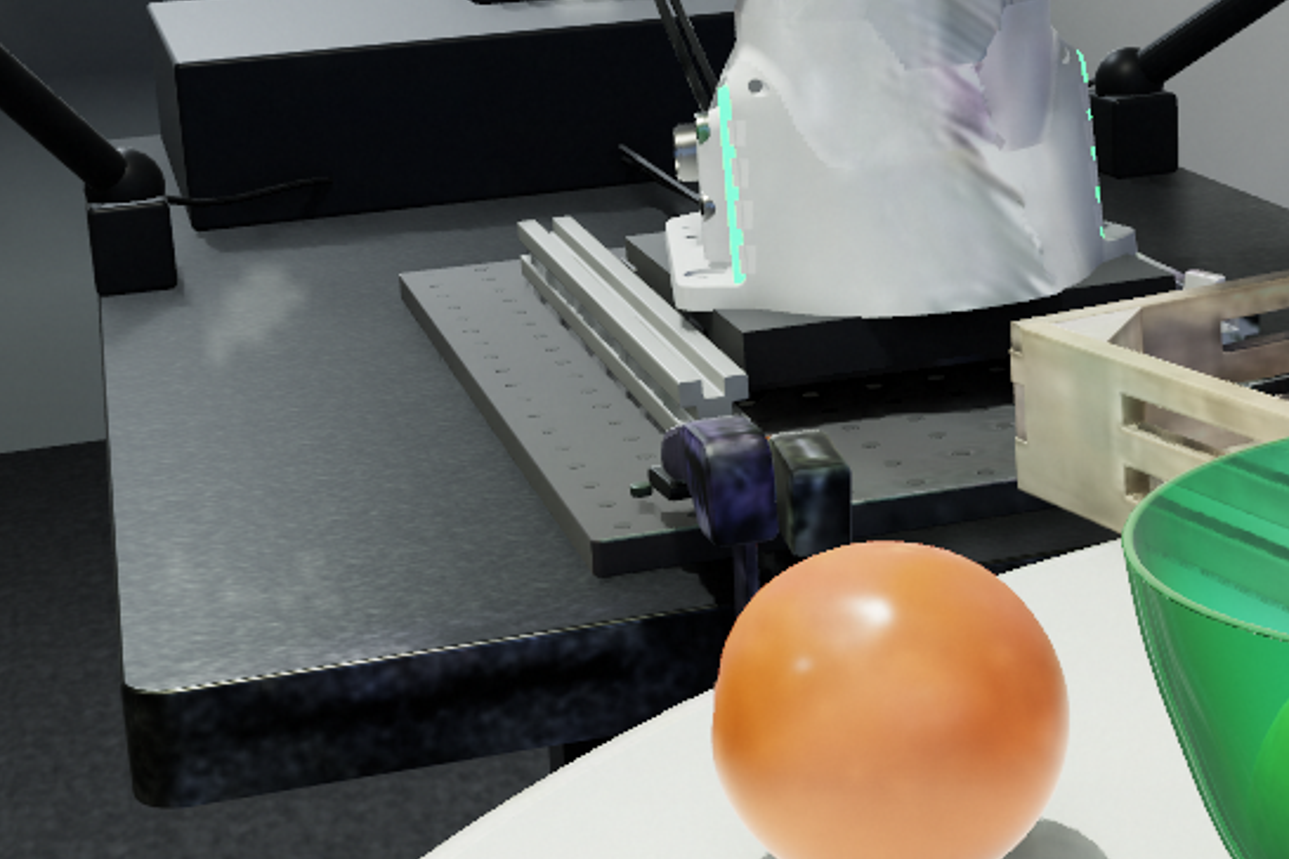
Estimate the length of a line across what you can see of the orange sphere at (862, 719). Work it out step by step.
Actual size ≈ 7.0 cm
Edge pixels: (712, 719), (1069, 719)
Apparent size = 1069 − 712 = 357 px
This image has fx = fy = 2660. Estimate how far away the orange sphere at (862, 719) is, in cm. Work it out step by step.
Distance = focal length × actual size / apparent size = 2660 × 7.0 / 357 = 52.2 cm
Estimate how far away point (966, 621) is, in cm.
50.9
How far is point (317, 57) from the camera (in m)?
1.49
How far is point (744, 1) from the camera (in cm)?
99.7
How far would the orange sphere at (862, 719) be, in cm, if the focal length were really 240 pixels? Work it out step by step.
Distance = focal length × actual size / apparent size = 240 × 7.0 / 357 = 4.7 cm
